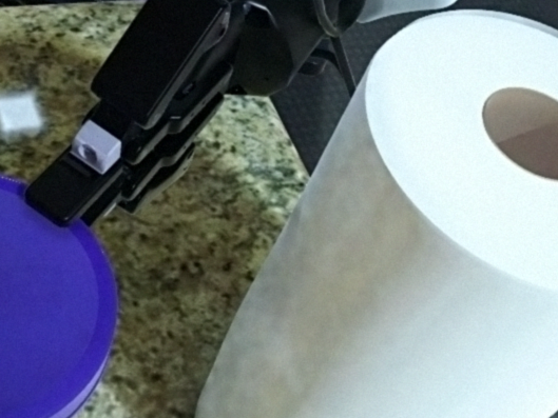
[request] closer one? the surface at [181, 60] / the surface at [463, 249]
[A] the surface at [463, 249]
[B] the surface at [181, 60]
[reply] [A] the surface at [463, 249]
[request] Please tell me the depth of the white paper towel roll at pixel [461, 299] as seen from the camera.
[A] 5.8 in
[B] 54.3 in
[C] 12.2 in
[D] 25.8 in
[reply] [C] 12.2 in
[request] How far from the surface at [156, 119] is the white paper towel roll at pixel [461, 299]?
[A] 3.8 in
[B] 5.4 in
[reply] [B] 5.4 in
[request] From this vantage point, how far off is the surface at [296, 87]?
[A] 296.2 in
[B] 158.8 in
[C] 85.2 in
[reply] [C] 85.2 in
